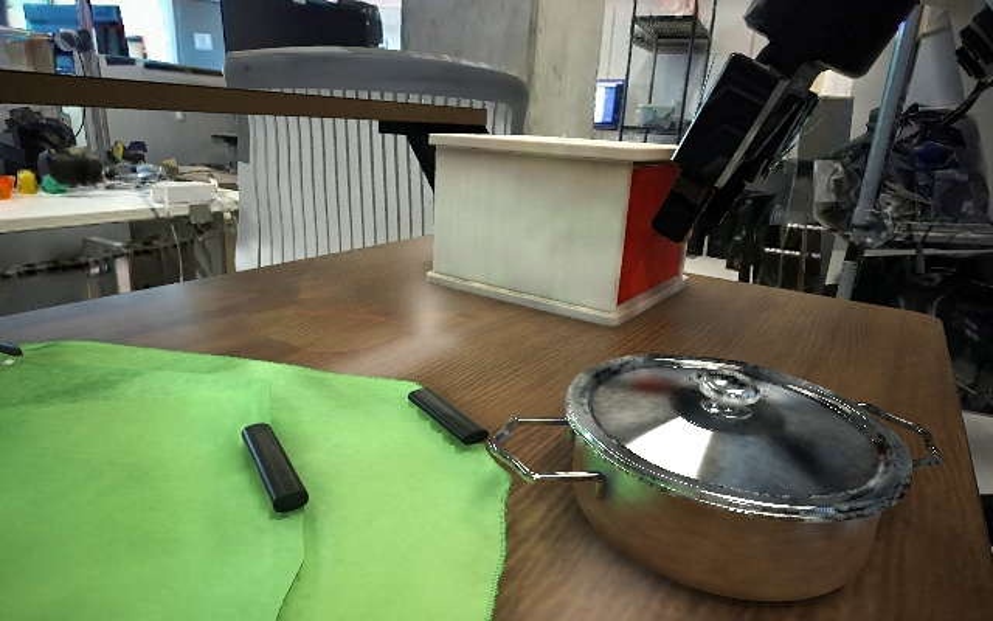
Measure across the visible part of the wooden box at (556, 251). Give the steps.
True span: about 10.9 cm
Edges: (553, 313), (563, 138)
Apparent span = sqrt((563 - 553)^2 + (313 - 138)^2) = 175 px
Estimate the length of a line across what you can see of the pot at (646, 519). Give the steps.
True span: about 9.3 cm
Edges: (521, 475), (870, 546)
Apparent span = sqrt((870 - 521)^2 + (546 - 475)^2) = 356 px
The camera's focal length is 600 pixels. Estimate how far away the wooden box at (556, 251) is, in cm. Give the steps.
Depth = focal length * true span / apparent span = 600 * 10.9 / 175 = 37.4 cm
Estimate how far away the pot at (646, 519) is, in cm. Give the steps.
Depth = focal length * true span / apparent span = 600 * 9.3 / 356 = 15.7 cm
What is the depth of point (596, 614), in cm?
15.2
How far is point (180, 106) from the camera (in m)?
0.343
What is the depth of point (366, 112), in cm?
45.9
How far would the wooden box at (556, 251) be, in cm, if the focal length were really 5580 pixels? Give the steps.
Depth = focal length * true span / apparent span = 5580 * 10.9 / 175 = 347.6 cm
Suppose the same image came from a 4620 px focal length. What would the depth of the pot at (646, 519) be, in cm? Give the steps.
Depth = focal length * true span / apparent span = 4620 * 9.3 / 356 = 120.7 cm
